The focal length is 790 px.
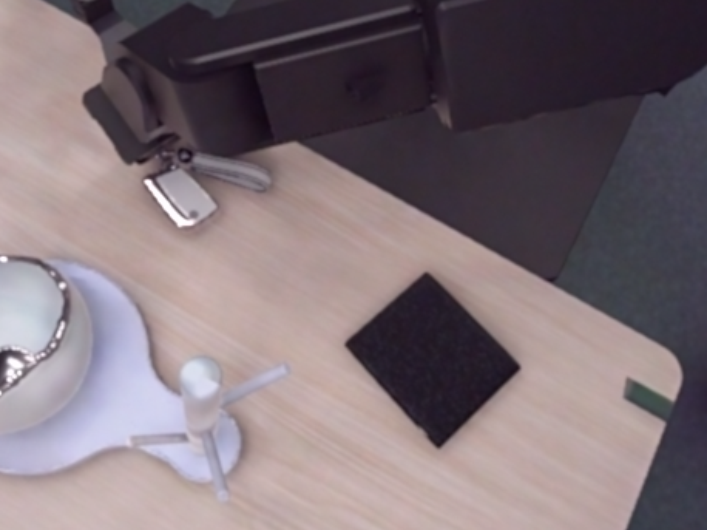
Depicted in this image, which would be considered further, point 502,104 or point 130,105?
point 130,105

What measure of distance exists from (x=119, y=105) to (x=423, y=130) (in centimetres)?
65.1

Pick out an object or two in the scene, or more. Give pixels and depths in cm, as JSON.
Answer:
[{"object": "black wallet", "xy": [431, 331], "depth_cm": 66.9}, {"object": "key fob keychain", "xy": [192, 215], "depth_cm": 66.9}]

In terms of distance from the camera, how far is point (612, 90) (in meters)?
0.463

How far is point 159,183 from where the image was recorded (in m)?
0.675

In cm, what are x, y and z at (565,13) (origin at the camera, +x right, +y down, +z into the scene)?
(11.4, -13.6, 43.5)

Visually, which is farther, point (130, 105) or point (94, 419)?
point (94, 419)

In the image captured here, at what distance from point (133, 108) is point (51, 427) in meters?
0.252

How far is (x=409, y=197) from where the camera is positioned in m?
1.108

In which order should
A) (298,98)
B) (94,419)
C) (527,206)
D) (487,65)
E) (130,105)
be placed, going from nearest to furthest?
1. (487,65)
2. (298,98)
3. (130,105)
4. (94,419)
5. (527,206)

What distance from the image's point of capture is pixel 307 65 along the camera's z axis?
461mm

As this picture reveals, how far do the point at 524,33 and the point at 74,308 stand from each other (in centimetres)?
34.7

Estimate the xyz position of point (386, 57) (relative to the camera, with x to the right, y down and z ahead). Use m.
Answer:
(0.019, -0.123, 0.467)

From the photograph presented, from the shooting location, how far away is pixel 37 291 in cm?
60.4

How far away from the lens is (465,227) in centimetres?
110.5

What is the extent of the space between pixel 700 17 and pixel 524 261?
66.9cm

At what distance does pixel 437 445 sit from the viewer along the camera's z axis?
0.648 meters

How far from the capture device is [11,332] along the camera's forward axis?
60.6cm
